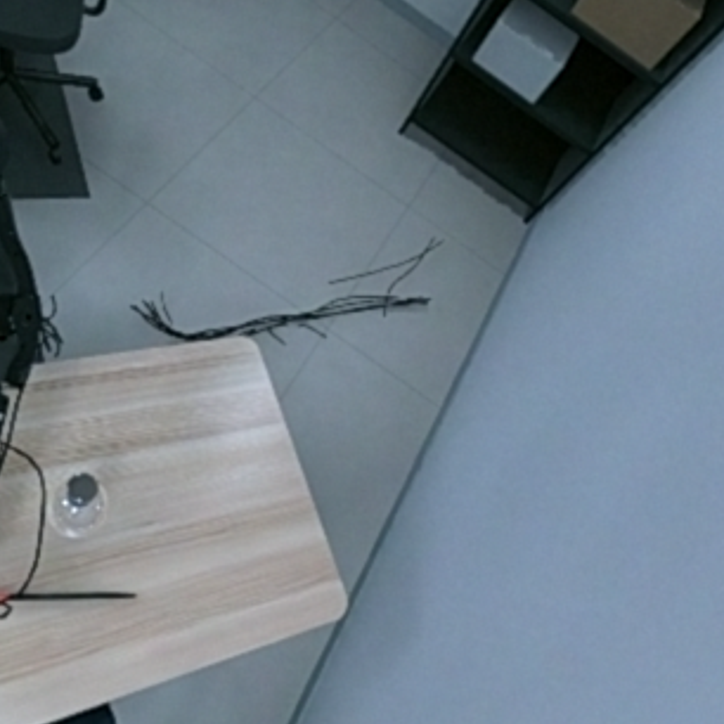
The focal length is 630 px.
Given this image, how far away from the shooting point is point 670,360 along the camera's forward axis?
50.56 inches

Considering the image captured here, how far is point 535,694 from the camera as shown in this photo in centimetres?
95.4

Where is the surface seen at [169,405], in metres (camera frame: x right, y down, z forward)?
(-0.380, 0.090, 1.179)

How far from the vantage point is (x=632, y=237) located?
1889 millimetres

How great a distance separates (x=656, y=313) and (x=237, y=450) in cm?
92.9

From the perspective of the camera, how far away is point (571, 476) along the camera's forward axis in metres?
1.300

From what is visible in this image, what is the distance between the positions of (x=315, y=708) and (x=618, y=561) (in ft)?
3.211

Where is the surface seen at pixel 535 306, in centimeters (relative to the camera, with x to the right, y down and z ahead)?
(55.0, -16.6, 224.8)

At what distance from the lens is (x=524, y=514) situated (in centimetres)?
135.6

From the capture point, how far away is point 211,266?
7.421ft

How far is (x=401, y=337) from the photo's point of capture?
2490 mm

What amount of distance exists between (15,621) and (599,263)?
5.761ft

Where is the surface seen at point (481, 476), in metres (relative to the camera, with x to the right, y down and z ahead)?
(0.291, 0.308, 1.679)

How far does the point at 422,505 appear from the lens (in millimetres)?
1919

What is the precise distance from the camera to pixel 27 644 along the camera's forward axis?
0.887 meters
